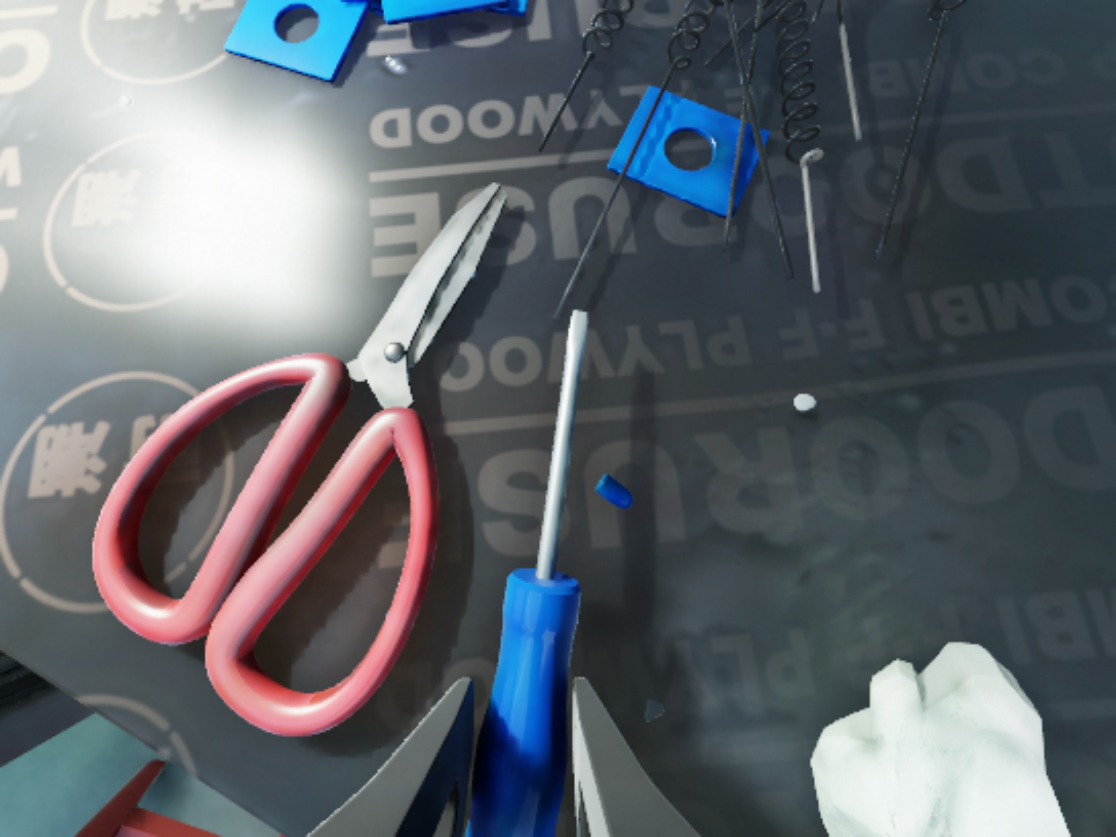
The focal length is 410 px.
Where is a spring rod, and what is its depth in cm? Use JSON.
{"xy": [776, 212], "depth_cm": 8.7}
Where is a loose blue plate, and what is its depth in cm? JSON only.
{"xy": [719, 126], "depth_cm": 13.1}
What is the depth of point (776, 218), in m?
0.09
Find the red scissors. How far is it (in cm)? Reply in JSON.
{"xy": [238, 614], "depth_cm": 9.7}
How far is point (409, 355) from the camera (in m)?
0.12
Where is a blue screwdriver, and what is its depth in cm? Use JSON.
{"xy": [511, 747], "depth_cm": 7.6}
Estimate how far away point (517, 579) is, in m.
0.09
